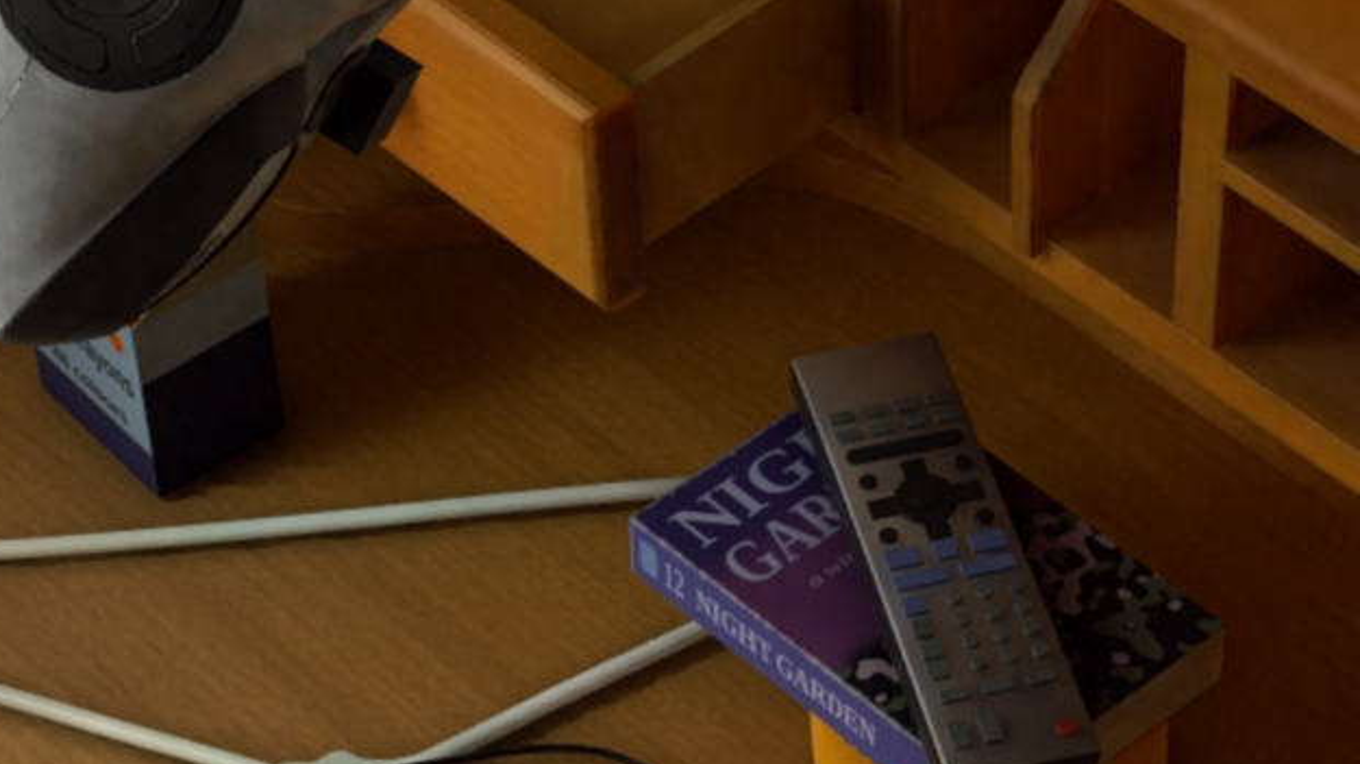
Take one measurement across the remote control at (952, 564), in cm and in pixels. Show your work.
True size ≈ 5.2 cm
Opposite edges: (868, 596), (1020, 540)
Apparent size = √((1020 - 868)² + (596 - 540)²) = 162 px
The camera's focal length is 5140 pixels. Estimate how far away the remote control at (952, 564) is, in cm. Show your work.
Distance from the camera = focal length · true size / apparent size = 5140 · 5.2 / 162 = 165.0 cm
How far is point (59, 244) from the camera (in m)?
1.356
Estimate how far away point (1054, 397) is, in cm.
179.8
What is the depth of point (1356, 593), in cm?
172.8
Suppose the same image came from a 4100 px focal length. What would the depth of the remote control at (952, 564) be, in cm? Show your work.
Distance from the camera = focal length · true size / apparent size = 4100 · 5.2 / 162 = 131.6 cm
